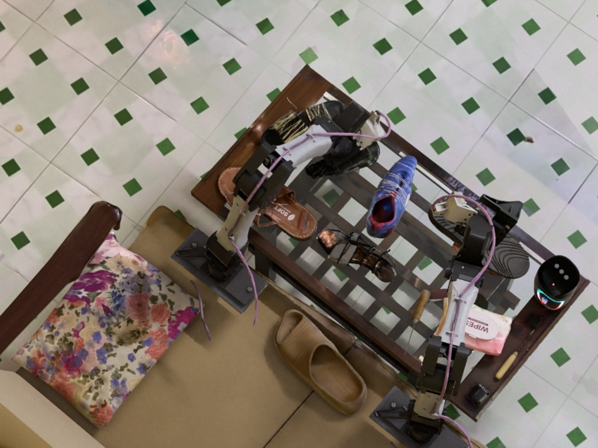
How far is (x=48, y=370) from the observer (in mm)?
4415

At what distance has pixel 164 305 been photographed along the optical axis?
4.46m

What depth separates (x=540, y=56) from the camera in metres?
5.13

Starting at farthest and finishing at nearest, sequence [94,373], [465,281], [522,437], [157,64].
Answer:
[157,64] → [522,437] → [94,373] → [465,281]

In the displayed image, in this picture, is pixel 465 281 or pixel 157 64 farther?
pixel 157 64

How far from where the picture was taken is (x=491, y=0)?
5.18 meters

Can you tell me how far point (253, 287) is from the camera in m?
4.29

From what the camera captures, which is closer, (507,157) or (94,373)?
(94,373)

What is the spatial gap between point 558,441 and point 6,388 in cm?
148.6

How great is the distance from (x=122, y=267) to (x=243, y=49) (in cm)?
93.2

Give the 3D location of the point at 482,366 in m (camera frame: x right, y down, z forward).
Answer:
(0.440, 0.340, 4.390)

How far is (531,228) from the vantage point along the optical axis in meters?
4.96

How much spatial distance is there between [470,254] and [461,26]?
4.085ft

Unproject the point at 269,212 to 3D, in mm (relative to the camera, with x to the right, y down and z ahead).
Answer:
(-72, -28, 4489)

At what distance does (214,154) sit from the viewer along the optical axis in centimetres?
501.8

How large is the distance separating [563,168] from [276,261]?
0.98m

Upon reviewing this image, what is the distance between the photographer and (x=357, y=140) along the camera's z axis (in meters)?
4.42

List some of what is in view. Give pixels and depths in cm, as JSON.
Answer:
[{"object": "blue shoe", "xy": [385, 205], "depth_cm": 450.5}, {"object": "tan slide", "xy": [312, 360], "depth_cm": 445.6}, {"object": "dark strappy sandal", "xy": [347, 249], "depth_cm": 443.8}, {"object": "floral cushion", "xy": [114, 293], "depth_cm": 443.4}, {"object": "black rounded cylinder", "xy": [560, 275], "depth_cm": 432.5}]
